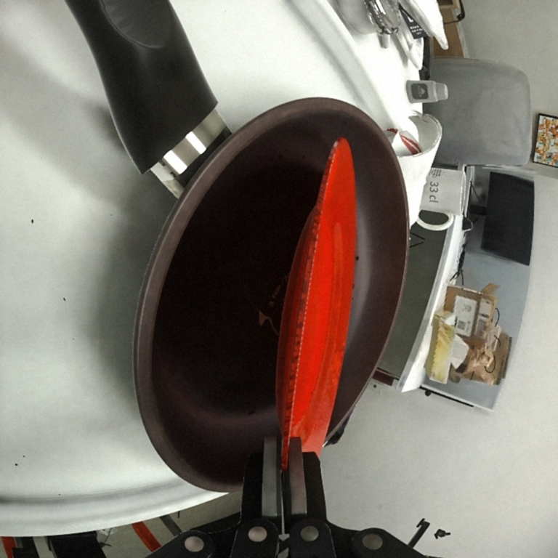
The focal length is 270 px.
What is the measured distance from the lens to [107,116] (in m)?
0.10

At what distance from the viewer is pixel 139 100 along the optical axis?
6.2cm

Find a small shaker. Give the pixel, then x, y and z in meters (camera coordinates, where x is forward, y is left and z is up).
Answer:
[415, 91], at (0.353, -0.235, 0.322)

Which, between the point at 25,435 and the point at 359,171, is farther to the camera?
the point at 359,171

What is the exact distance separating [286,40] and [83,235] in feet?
0.67

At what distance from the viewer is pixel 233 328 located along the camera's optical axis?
0.19 metres

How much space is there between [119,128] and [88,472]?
0.677 feet

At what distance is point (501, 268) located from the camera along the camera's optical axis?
140.1cm

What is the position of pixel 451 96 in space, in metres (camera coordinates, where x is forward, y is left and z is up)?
(0.854, -0.769, 0.814)

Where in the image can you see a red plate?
(328, 245)

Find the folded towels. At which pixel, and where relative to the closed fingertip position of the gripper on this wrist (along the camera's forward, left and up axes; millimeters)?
(431, 9), offset (132, -241, 502)

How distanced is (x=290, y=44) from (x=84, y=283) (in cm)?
22.5

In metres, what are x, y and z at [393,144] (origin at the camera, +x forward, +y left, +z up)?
(0.245, -0.120, 0.141)

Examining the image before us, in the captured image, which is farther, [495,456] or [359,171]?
[495,456]

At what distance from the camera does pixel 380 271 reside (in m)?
0.32

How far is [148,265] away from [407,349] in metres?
1.85

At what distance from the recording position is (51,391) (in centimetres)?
10.4

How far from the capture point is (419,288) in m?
1.73

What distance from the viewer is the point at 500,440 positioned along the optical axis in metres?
1.05

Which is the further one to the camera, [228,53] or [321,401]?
[321,401]

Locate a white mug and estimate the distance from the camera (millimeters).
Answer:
(445,188), 388 millimeters
